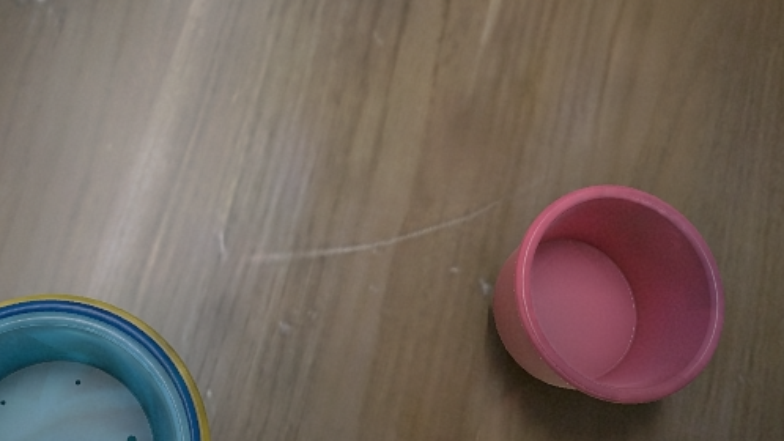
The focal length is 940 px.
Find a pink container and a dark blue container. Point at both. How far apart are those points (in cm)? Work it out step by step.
Pink container: at (638, 320), depth ~ 33.3 cm
Dark blue container: at (54, 303), depth ~ 25.9 cm
Difference in the image plane ~ 18.8 cm
Depth difference = 33.3 - 25.9 = 7.4 cm
Distance = sqrt(difference in the image plane**2 + depth difference**2) = sqrt(18.8**2 + 7.4**2) = 20.2 cm
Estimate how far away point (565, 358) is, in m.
0.33
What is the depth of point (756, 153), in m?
0.36
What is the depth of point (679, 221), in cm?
30.2
